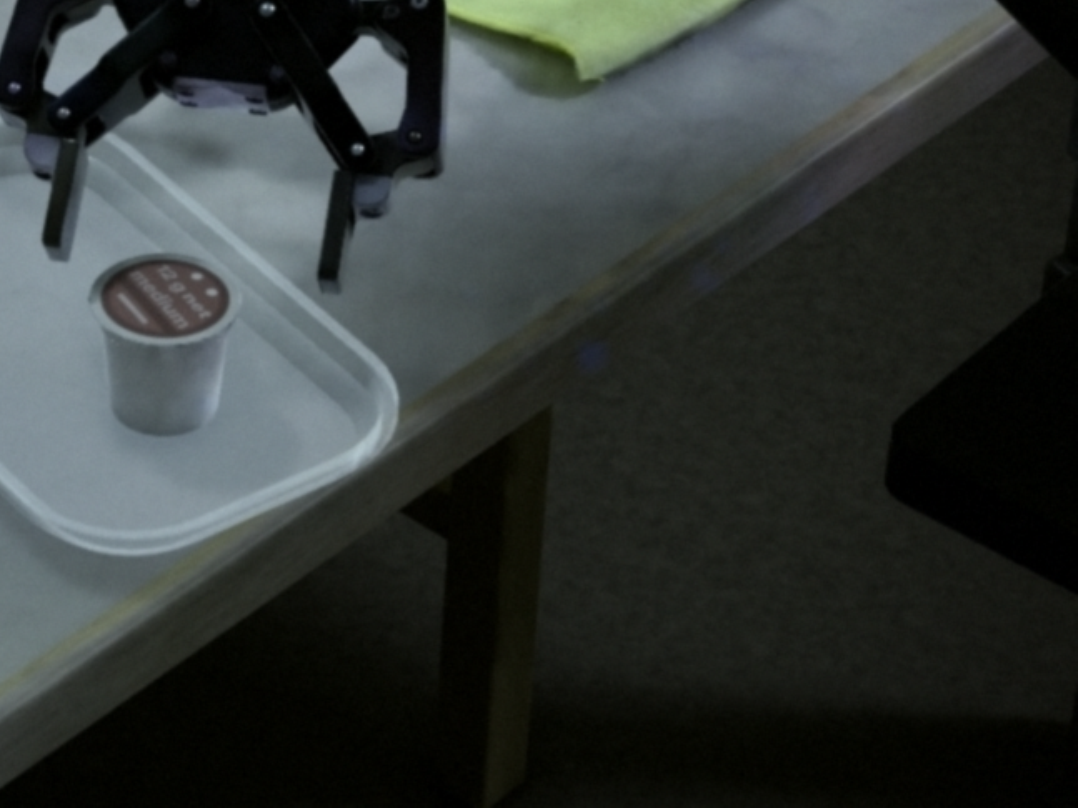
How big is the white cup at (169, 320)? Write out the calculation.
True size ≈ 6.1 cm
Edge pixels: (156, 253), (191, 431)
Size in pixels = √((191 − 156)² + (431 − 253)²) = 181 px
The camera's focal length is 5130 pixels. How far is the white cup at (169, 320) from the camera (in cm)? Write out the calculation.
Distance from the camera = focal length × true size ÷ size in pixels = 5130 × 6.1 ÷ 181 = 172.9 cm
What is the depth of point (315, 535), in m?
1.701
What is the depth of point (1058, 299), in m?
1.825
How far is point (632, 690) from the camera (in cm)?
275.4
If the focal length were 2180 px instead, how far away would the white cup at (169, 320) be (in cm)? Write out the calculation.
Distance from the camera = focal length × true size ÷ size in pixels = 2180 × 6.1 ÷ 181 = 73.5 cm
